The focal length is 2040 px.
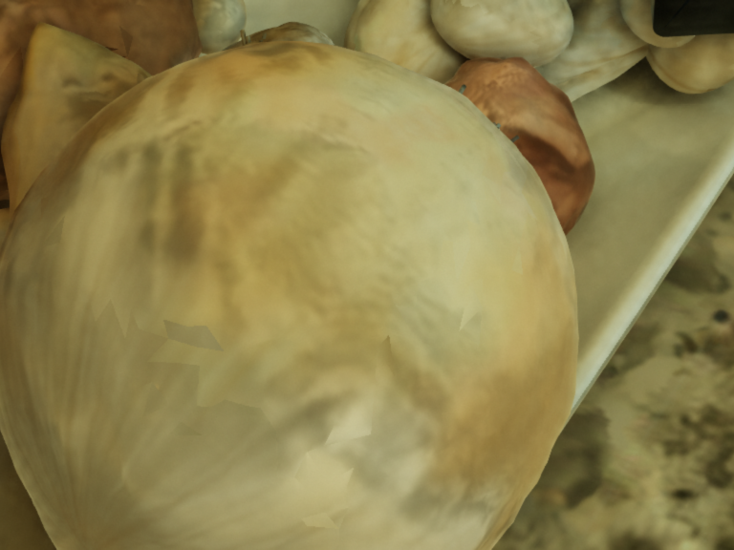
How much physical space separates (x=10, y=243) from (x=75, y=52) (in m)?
0.07

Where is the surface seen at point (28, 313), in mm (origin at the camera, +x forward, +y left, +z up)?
(296, 49, -6)

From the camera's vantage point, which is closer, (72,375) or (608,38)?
(72,375)

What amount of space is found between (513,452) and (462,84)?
0.354 feet

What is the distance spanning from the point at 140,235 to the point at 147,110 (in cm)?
2.2

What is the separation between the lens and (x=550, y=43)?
1.270ft

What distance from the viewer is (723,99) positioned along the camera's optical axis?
0.41 metres

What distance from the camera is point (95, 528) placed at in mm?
294

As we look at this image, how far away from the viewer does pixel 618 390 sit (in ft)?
1.27

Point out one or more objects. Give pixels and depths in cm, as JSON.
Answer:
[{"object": "onion", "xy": [160, 313], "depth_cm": 28.1}]

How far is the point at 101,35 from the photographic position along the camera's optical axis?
37.2 cm

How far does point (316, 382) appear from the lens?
10.91 inches

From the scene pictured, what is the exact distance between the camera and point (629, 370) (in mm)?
390

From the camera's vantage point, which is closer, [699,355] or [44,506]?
[44,506]

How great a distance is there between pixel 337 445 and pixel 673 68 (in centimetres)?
14.9

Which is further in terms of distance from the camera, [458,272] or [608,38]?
[608,38]

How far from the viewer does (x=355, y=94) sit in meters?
0.30

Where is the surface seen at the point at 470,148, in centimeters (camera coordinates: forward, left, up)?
(30.2, -1.5, 1.9)
